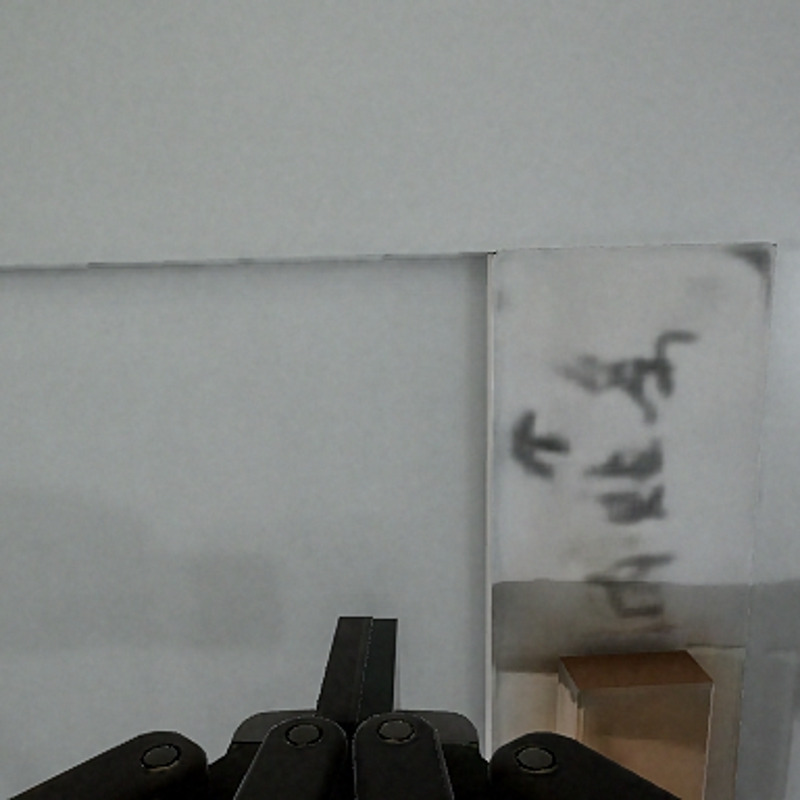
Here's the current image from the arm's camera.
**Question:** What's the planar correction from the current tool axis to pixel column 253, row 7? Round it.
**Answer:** Left by 1 in, up by 5 in.

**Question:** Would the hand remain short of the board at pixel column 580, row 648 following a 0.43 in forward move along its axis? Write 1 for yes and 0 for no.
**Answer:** 1

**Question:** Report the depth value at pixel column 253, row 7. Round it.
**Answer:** 6 in.

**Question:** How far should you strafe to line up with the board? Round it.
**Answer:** Right by 2 in.

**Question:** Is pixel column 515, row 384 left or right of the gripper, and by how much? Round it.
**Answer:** Right by 1 in.

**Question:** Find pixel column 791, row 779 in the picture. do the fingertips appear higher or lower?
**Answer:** Higher.

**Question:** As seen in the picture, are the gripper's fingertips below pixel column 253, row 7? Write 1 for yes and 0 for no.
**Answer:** 1.

